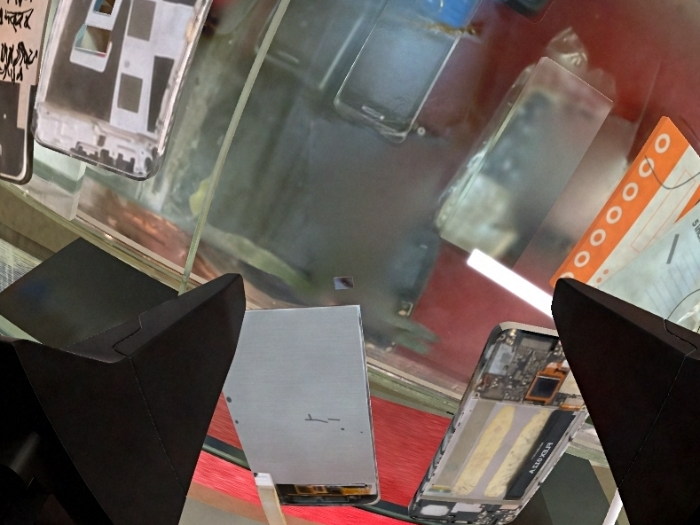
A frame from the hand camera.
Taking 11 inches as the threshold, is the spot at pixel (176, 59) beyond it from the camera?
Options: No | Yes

No

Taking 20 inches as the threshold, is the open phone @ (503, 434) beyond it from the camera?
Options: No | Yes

No

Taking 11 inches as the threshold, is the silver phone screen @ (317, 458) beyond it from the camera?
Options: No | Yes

No

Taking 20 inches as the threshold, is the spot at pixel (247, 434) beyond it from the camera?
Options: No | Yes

No

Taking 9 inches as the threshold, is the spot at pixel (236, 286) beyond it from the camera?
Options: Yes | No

No

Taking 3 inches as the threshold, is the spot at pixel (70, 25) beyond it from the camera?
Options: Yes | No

Yes

